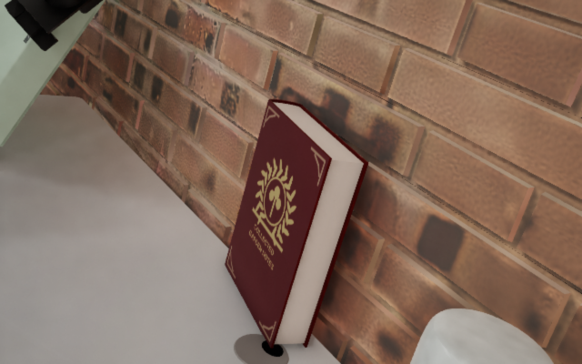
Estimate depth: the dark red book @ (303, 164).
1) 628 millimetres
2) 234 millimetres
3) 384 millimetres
1) 628 millimetres
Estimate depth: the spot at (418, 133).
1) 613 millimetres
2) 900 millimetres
1) 613 millimetres
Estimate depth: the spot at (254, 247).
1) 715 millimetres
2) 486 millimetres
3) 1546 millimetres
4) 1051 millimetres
1) 715 millimetres
